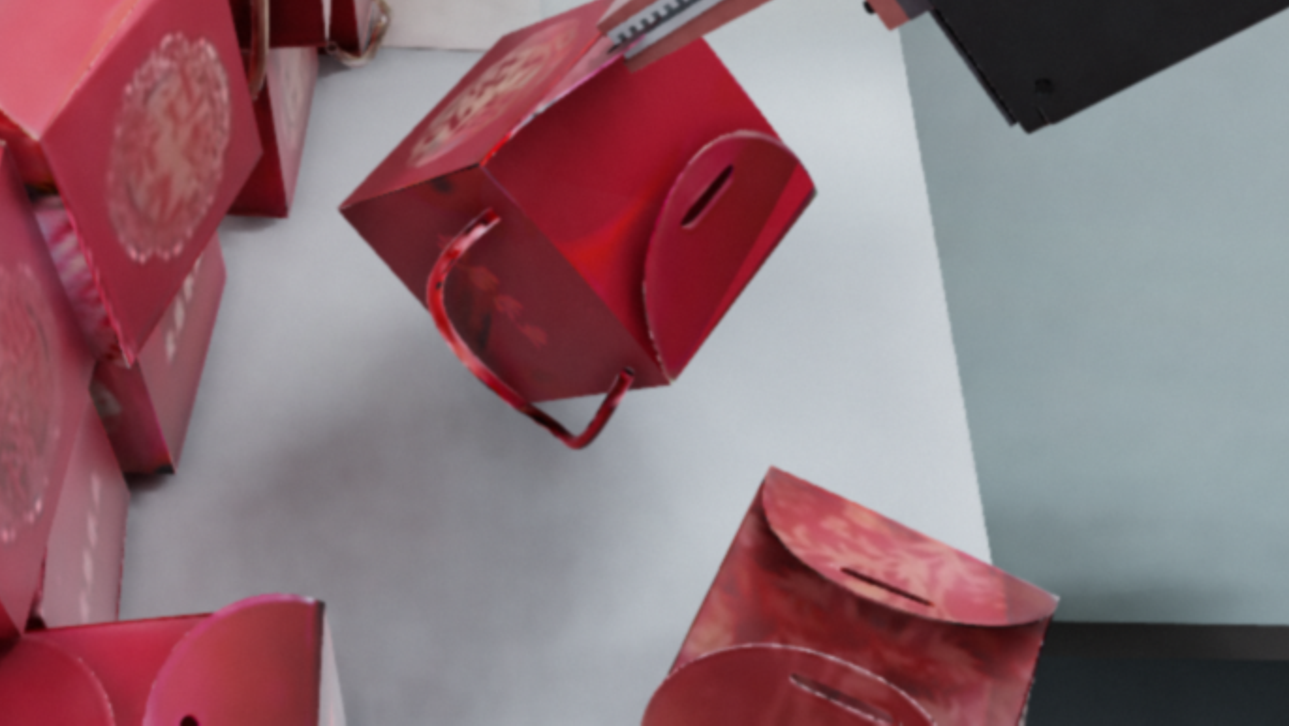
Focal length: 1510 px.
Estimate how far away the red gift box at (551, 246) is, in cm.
47.3
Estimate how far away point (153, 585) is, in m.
0.497
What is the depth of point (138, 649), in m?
0.394
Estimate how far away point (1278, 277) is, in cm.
97.8
